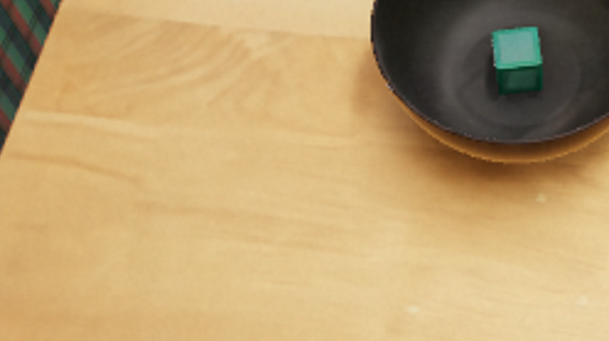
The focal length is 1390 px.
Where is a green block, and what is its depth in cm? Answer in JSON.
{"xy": [524, 50], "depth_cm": 83.4}
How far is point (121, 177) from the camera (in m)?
0.842
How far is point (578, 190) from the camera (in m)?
0.824
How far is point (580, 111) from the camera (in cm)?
84.2
